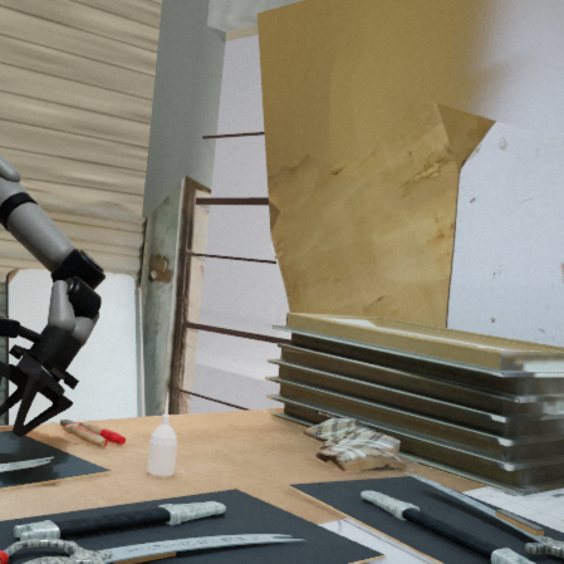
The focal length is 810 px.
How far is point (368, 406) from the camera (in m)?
1.463
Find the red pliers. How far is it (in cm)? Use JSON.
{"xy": [91, 430], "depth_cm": 136.0}
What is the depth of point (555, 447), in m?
1.347
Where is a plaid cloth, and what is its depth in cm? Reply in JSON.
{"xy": [377, 449], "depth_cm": 133.4}
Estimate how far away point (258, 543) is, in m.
0.900
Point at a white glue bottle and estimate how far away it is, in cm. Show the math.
Location: (160, 454)
Edge pixels: (160, 475), (164, 425)
Size in the image = sqrt((164 - 160)**2 + (475 - 425)**2) = 50 px
True size ~ 7.0 cm
Depth = focal length * true size / size in the image = 810 * 7.0 / 50 = 113.4 cm
